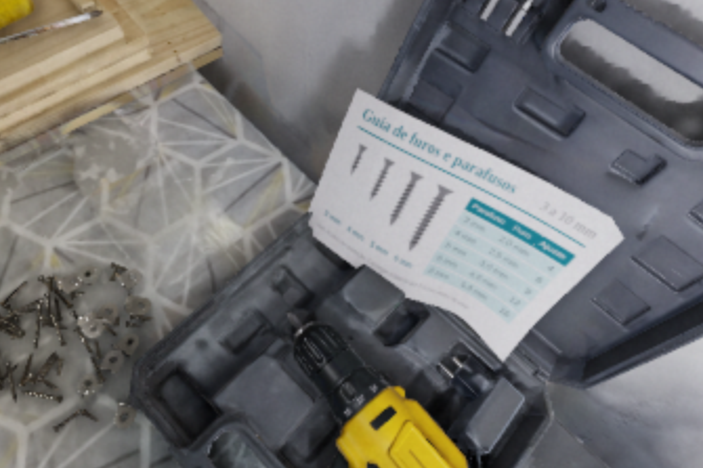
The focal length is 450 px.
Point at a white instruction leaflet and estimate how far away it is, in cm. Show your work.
Position in the image: (401, 215)
Edge pixels: (330, 153), (564, 293)
Span in pixels = sqrt((564 - 330)^2 + (293 - 153)^2) = 273 px
True span ≈ 20.3 cm
Distance = focal length * true span / span in pixels = 450 * 20.3 / 273 = 33.5 cm
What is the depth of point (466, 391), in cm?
35.7
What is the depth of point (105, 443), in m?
0.346
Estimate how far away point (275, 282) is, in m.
0.401
